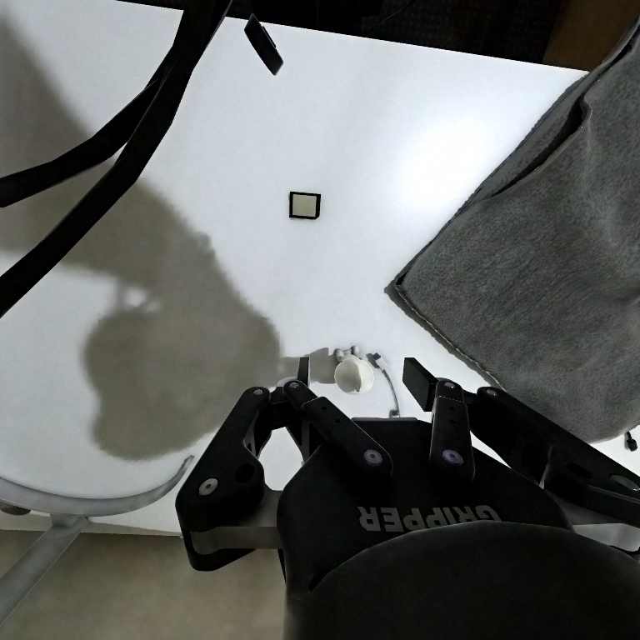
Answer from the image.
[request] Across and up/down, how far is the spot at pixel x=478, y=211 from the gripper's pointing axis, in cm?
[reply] right by 13.5, up by 13.3
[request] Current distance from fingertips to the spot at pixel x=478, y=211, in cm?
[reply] 20.4
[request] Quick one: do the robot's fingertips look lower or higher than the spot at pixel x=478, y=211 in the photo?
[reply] Lower.
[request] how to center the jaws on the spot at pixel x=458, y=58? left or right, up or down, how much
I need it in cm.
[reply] right by 9.4, up by 25.5
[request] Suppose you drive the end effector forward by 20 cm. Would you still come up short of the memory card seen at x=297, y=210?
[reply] No.
